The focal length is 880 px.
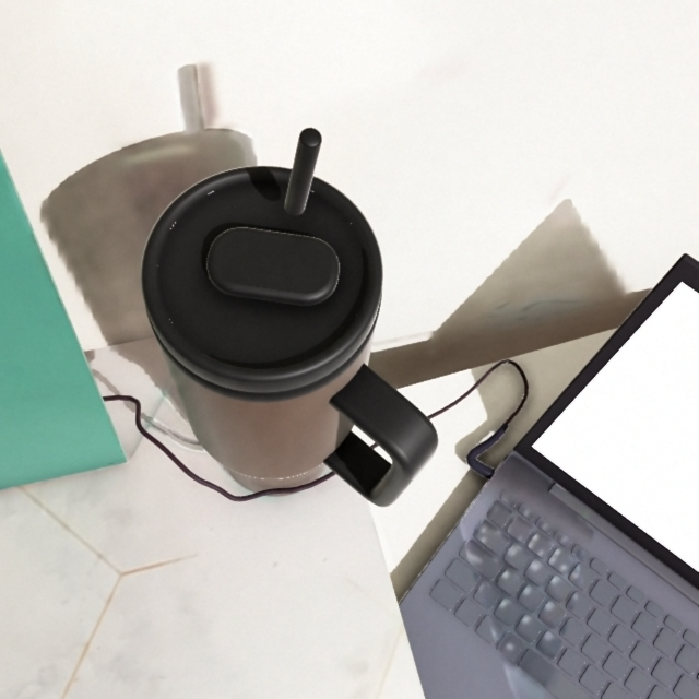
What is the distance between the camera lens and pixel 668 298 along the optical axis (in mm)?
524

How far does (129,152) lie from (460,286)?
33.1cm

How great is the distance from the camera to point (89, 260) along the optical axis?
506 mm

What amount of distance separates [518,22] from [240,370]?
8.29 inches

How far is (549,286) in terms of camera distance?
73.9 cm

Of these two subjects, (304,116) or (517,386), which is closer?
(304,116)

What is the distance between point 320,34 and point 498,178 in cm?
19.4

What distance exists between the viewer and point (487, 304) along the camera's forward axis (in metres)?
0.739

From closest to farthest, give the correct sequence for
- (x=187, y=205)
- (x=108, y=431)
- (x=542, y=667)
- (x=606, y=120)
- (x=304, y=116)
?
(x=187, y=205) < (x=304, y=116) < (x=606, y=120) < (x=108, y=431) < (x=542, y=667)

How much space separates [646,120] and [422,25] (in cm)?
19.4

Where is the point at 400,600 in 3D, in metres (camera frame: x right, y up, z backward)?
(0.038, -0.186, -0.651)

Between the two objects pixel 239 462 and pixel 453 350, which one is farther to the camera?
pixel 453 350

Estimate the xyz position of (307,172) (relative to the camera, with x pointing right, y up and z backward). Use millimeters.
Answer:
(-15, 65, -320)

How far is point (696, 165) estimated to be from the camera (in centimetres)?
59.5

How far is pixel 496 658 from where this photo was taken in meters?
0.627

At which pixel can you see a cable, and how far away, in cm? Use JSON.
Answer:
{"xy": [244, 498], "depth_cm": 54.2}

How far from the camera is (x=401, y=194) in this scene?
20.80 inches

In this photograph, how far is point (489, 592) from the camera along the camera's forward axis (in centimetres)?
64.2

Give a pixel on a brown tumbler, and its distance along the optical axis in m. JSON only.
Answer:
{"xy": [282, 424], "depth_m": 0.393}
